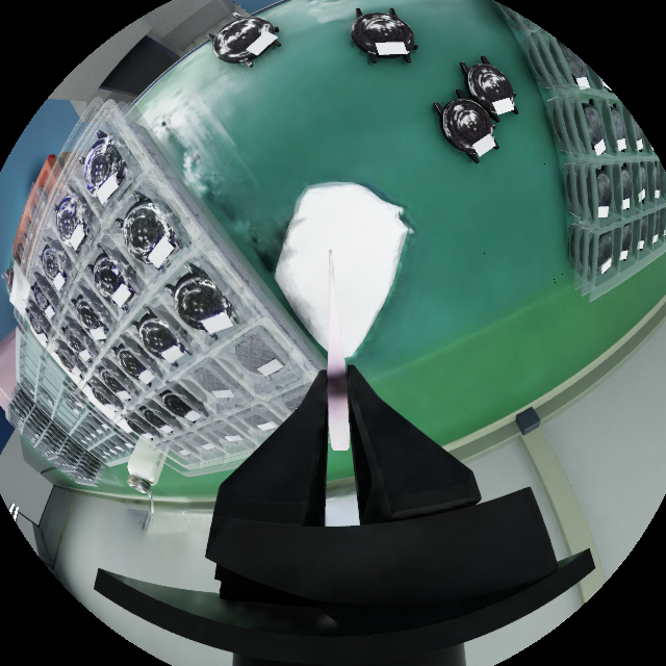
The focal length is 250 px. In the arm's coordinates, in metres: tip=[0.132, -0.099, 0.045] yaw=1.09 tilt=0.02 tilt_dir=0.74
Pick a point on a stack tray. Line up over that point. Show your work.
Stack tray: pixel (583, 195)
Spot straight below the gripper: (331, 289)
Error right in the image ≈ 0.215 m
Error up in the image ≈ 0.110 m
Image right, in the arm's axes = (cos(yaw), sin(yaw)) = (cos(1.09), sin(1.09)) = (0.462, 0.887)
Image up, in the arm's axes = (-sin(yaw), cos(yaw)) = (-0.887, 0.462)
Move = error right × image right + error up × image up = 0.215 × (0.462, 0.887) + 0.110 × (-0.887, 0.462) = (0.002, 0.242) m
Target = tip + move = (0.132, -0.099) + (0.002, 0.242) = (0.134, 0.143) m
Length of the move = √(0.002² + 0.242²) = 0.242 m
Lined up to begin with (within 0.02 m)? 0.242 ≥ 0.02, so no
